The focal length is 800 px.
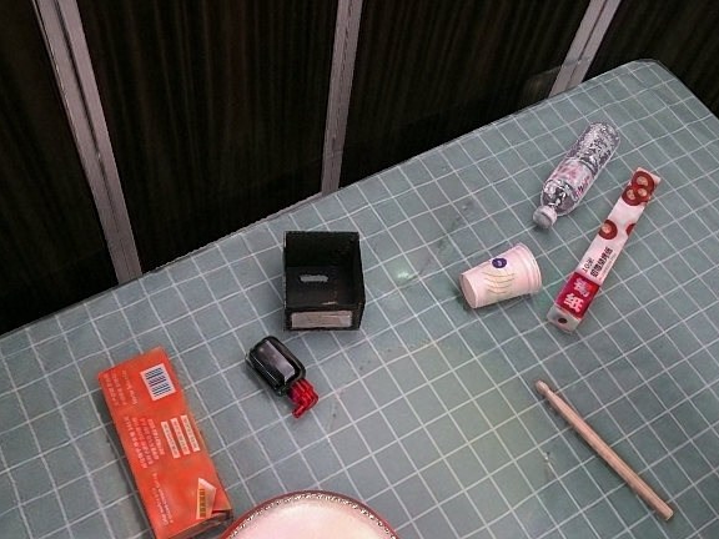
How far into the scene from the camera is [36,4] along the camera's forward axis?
115.0cm

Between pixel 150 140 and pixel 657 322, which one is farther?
pixel 150 140

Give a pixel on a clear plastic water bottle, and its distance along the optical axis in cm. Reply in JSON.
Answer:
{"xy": [578, 181], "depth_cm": 120.8}

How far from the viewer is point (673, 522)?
1.008 metres

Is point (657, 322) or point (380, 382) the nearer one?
point (380, 382)

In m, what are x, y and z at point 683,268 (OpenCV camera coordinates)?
(0.498, -0.001, 1.211)

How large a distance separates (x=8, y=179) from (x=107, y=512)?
0.645 metres

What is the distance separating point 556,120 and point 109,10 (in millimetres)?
735

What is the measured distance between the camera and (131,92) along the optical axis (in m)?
1.391

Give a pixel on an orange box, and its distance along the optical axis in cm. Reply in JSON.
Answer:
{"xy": [181, 452], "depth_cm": 96.3}

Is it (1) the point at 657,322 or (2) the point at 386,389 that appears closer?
(2) the point at 386,389

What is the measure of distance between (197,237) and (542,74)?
2.909 ft

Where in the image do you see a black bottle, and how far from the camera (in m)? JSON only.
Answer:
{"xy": [272, 374], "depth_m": 1.024}

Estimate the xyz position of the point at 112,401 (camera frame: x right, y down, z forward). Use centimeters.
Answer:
(-29.9, 16.0, 98.8)

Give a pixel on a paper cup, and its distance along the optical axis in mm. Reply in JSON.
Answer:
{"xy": [481, 280], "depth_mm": 1105}

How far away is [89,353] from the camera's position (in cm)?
106.2

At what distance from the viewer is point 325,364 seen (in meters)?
1.080

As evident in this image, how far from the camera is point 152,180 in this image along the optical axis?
1606 millimetres

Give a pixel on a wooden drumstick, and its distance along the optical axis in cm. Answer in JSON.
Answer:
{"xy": [614, 461], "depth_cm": 102.7}

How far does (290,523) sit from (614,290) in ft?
2.008

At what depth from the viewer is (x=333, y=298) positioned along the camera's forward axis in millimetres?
1131

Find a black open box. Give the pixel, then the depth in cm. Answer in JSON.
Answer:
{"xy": [328, 253], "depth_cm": 113.0}

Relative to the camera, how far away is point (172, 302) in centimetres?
111.0
